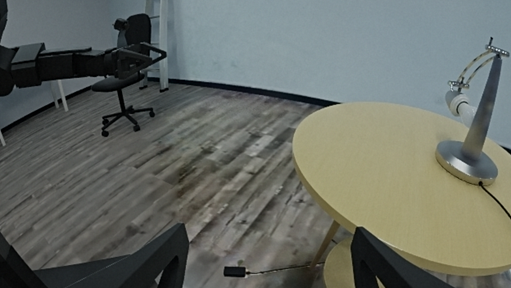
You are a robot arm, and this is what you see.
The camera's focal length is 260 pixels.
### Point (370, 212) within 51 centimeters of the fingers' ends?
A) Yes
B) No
A)

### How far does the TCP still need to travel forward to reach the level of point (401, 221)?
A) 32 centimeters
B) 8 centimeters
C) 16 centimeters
C)

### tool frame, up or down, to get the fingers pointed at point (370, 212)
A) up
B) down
B)

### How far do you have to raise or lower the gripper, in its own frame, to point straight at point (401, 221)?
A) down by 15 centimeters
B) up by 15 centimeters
A)

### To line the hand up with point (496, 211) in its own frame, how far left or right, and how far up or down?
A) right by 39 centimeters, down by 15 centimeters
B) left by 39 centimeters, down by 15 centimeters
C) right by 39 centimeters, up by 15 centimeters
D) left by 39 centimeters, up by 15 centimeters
A)

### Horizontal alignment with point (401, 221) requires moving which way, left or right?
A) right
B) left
A)

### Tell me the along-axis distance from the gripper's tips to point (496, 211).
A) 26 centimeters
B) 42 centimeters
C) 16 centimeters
C)

